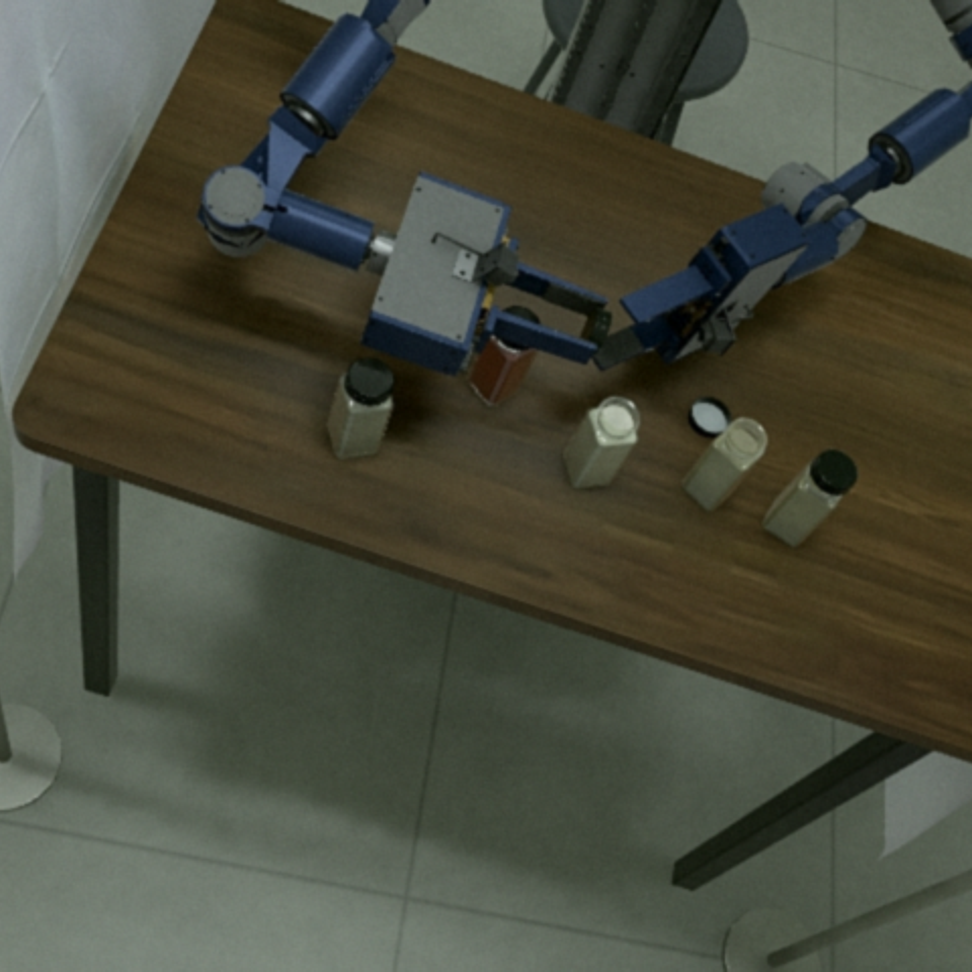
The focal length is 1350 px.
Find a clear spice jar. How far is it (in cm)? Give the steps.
Location: (600, 464)
Endpoints: (577, 430), (626, 459)
Apparent size = sqrt((626 - 577)**2 + (459 - 430)**2) = 57 px
Actual size ~ 5.0 cm
Depth = focal length * actual size / apparent size = 1350 * 5.0 / 57 = 118.4 cm
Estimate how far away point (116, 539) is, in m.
1.424
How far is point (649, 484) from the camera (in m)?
1.256
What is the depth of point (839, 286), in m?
1.437
